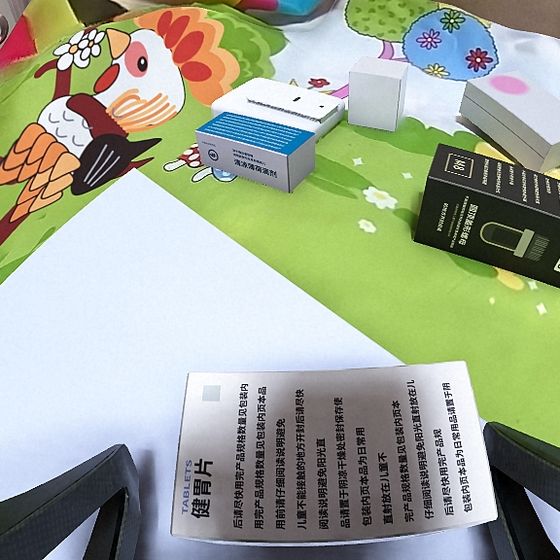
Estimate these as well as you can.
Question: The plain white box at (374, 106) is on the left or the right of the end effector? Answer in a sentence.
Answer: For alignment with the plain white box at (374, 106), the direction of travel is right.

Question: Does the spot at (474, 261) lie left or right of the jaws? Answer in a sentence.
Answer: For alignment with the spot at (474, 261), the direction of travel is right.

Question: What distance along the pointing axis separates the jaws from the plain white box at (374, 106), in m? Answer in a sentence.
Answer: The plain white box at (374, 106) lies ahead of the gripper tips, along the gripper axis, by 0.196 m.

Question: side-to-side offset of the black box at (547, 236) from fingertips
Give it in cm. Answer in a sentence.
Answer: I need to move sideways to line up with the black box at (547, 236), and the move is 10.9 cm right.

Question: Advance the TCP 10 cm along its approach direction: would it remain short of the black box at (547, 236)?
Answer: no

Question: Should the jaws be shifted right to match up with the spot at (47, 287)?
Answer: no

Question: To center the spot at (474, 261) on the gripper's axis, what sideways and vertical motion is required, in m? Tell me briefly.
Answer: You'd move 0.087 m right and 0.028 m up.

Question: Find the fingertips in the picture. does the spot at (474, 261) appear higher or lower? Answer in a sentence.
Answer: In the picture, the spot at (474, 261) appears higher than the fingertips.

